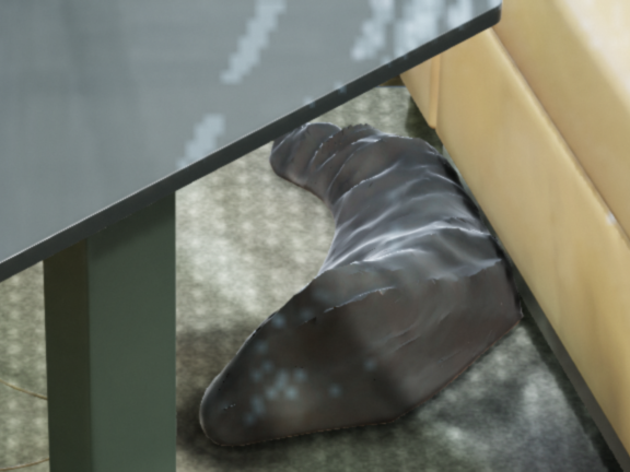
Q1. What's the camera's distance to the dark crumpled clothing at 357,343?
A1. 3.07m

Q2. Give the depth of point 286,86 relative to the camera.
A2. 2.20m

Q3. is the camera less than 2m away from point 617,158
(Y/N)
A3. N

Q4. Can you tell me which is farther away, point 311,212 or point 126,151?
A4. point 311,212

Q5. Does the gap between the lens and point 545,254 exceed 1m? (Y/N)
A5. Y

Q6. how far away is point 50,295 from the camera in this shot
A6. 2.27m

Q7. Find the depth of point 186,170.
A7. 2.13m

